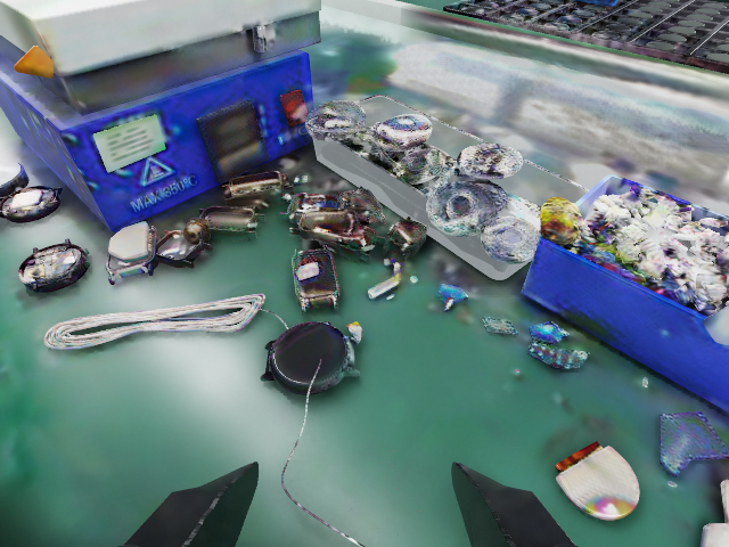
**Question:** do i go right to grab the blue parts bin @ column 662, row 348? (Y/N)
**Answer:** Y

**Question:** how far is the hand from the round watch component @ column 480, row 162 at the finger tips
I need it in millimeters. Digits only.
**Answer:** 258

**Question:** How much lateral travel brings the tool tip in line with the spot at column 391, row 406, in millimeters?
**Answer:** right: 17

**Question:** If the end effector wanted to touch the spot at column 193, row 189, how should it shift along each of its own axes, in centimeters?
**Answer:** left: 14.0; up: 13.8; forward: 21.3

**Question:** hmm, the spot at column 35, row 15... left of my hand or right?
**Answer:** left

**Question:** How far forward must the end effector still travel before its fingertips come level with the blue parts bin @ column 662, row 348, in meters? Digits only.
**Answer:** 0.091

